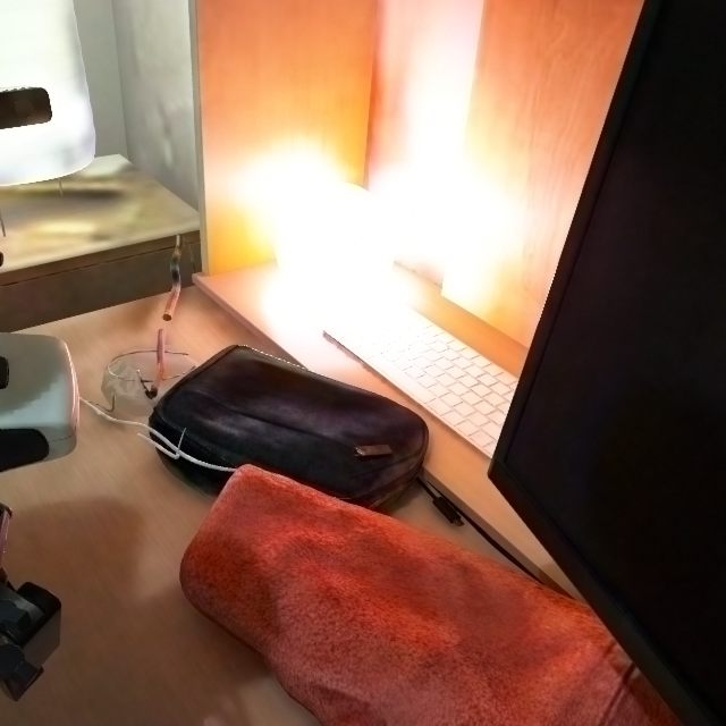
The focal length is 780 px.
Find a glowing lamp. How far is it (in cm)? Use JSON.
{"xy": [312, 244], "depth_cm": 86.7}
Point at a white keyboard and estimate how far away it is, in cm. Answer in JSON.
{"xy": [425, 349], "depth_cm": 85.4}
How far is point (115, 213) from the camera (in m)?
1.283
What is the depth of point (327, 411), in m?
0.702
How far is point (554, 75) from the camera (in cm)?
75.3
